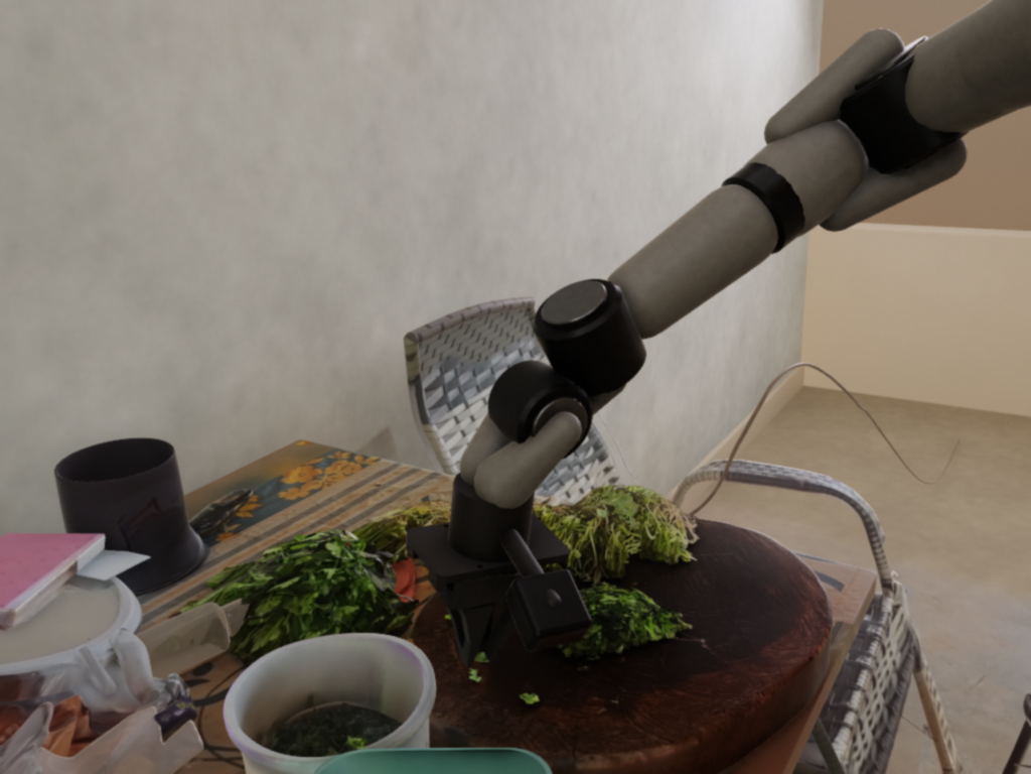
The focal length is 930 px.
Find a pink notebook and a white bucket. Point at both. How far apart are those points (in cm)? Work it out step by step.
Pink notebook: pixel (31, 571), depth: about 87.6 cm
White bucket: pixel (291, 668), depth: about 73.5 cm
Difference across the image: about 28.2 cm
Depth difference = 87.6 - 73.5 = 14.1 cm
Straight-line distance = sqrt(difference across the image^2 + depth difference^2) = sqrt(28.2^2 + 14.1^2) = 31.5 cm
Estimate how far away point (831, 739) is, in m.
1.377
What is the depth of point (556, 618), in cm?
57.3
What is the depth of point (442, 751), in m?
0.594
